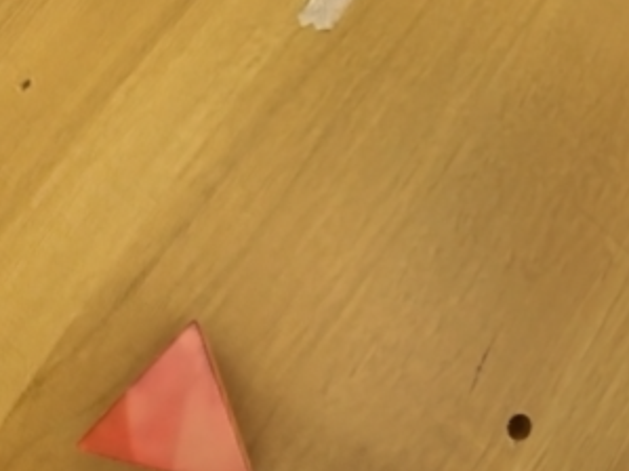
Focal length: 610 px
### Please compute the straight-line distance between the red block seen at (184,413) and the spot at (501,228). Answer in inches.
5.0 inches.

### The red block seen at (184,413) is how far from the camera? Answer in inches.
5.8 inches.

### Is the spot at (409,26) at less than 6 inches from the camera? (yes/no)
No.

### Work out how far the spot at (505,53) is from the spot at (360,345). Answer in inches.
4.9 inches.

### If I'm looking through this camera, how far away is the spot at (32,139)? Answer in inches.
7.6 inches.

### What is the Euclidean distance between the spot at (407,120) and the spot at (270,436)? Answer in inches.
4.6 inches.

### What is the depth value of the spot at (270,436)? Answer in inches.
7.4 inches.

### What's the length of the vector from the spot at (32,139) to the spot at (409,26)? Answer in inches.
5.6 inches.

